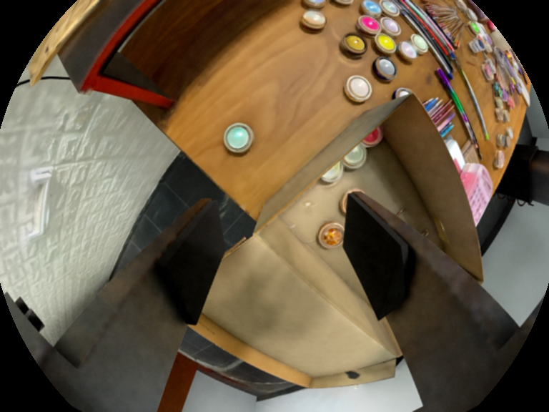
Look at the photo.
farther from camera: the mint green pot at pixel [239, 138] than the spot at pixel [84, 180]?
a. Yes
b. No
b
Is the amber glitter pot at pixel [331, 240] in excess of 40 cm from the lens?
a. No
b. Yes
a
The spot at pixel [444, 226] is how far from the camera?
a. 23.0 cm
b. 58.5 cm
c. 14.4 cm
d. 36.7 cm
a
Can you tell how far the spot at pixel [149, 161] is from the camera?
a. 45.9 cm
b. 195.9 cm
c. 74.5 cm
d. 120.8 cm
c
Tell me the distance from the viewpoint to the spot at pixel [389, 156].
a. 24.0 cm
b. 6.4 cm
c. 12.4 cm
a
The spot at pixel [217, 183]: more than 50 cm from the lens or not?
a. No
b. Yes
a
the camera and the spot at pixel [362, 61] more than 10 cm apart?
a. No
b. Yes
b
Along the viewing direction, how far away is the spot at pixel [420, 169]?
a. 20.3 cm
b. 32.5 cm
a
